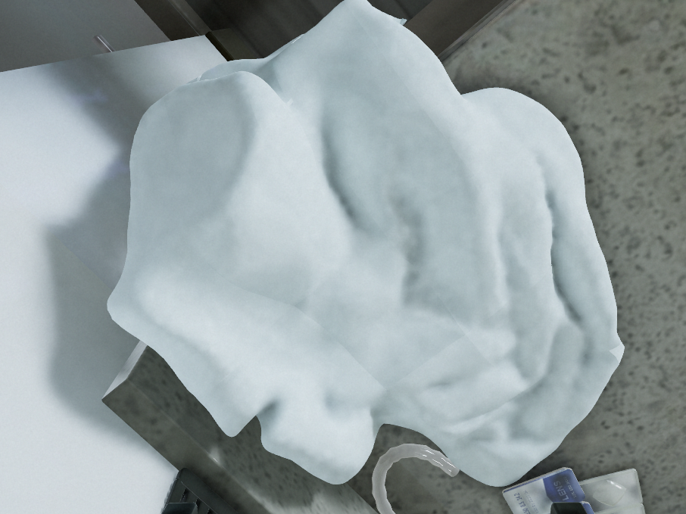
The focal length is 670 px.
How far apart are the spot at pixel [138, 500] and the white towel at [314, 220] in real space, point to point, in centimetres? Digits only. 14.8
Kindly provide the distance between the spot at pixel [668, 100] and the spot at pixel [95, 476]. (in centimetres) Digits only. 33.3
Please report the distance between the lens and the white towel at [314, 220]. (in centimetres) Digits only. 29.4
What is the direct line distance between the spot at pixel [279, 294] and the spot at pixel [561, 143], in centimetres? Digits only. 15.6
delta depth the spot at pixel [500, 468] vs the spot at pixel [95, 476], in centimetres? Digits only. 11.0
